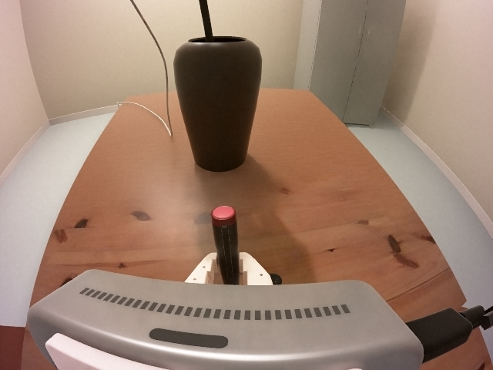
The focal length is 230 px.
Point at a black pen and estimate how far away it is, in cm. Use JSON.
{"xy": [226, 224], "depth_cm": 11.1}
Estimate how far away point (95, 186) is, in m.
0.427
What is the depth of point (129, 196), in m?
0.411
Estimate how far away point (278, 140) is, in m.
0.573
